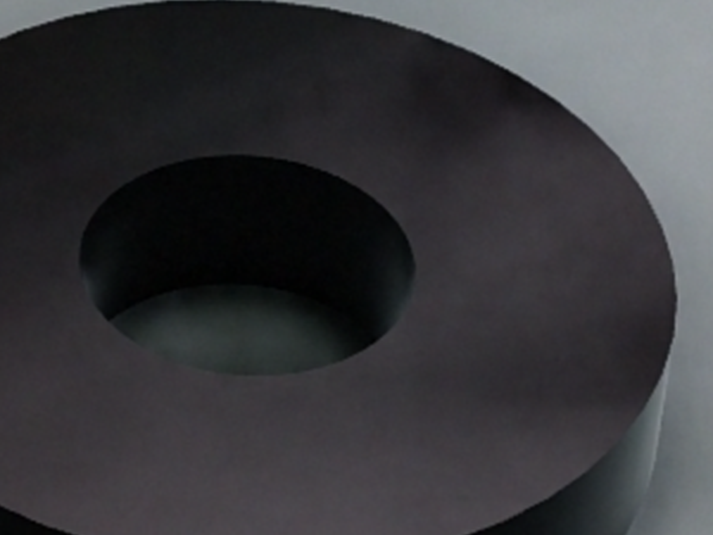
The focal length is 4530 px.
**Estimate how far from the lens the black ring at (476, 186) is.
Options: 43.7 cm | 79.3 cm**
43.7 cm

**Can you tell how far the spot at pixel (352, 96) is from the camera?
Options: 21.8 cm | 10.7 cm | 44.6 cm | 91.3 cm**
44.6 cm

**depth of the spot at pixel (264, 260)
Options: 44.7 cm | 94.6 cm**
44.7 cm

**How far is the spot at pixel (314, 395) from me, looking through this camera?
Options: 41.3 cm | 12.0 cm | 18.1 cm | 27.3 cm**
41.3 cm

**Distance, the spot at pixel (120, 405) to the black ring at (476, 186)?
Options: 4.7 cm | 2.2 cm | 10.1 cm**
4.7 cm

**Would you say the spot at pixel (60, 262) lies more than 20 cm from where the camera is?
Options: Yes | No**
Yes

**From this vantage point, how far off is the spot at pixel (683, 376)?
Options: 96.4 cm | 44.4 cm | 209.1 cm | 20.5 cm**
44.4 cm

